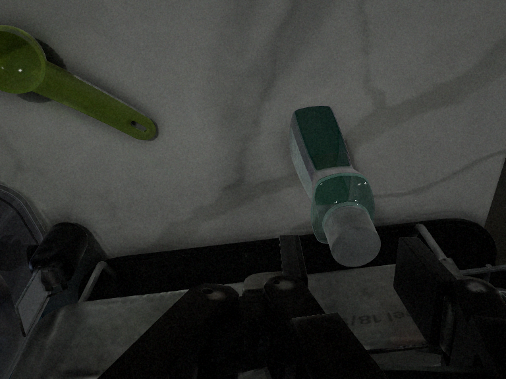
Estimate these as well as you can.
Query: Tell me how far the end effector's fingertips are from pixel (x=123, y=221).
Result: approximately 223 mm
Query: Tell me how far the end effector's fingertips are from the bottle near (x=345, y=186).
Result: approximately 61 mm
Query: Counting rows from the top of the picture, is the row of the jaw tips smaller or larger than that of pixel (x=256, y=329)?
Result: smaller
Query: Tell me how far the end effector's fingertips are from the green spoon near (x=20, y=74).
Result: approximately 235 mm
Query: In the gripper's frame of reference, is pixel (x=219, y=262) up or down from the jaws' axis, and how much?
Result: down: 84 mm
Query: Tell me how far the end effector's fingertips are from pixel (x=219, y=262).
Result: approximately 206 mm
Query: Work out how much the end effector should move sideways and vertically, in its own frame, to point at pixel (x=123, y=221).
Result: left: 136 mm, down: 45 mm
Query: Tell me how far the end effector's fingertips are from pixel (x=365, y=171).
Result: approximately 174 mm
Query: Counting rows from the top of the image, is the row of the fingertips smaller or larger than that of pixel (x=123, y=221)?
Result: larger
